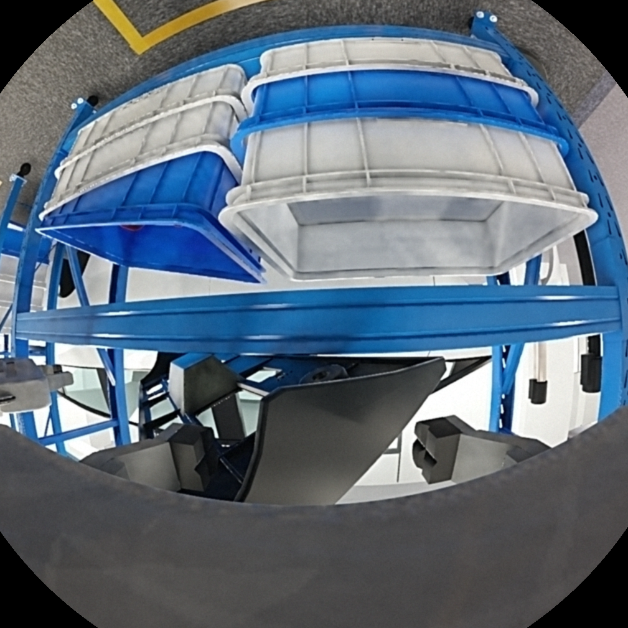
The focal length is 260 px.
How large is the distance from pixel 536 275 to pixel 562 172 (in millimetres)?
264

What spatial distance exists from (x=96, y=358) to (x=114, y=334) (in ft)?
5.380

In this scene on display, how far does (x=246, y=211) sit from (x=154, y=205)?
0.133m

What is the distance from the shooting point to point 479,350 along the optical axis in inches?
41.28

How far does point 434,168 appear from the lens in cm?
23.6

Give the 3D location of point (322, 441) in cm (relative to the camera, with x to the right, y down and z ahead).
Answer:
(0.3, 4.1, 7.8)

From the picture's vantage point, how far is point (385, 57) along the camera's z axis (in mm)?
265

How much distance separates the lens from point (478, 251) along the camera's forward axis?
0.520 m

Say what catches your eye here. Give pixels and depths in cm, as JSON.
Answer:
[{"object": "white bin", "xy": [228, 89], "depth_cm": 30.8}, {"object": "rack", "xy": [472, 315], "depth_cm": 20.7}]

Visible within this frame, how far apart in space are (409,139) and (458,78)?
18.2 centimetres

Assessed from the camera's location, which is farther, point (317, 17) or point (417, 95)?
point (317, 17)

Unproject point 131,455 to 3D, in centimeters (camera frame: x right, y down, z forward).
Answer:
(-4.9, 3.8, 5.1)

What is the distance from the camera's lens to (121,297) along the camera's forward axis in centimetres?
72.0

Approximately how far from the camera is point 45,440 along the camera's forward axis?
364 millimetres

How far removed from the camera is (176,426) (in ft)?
0.245

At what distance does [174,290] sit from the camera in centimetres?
115.3

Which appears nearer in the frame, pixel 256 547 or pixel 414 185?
pixel 256 547

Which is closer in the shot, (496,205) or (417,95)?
(417,95)
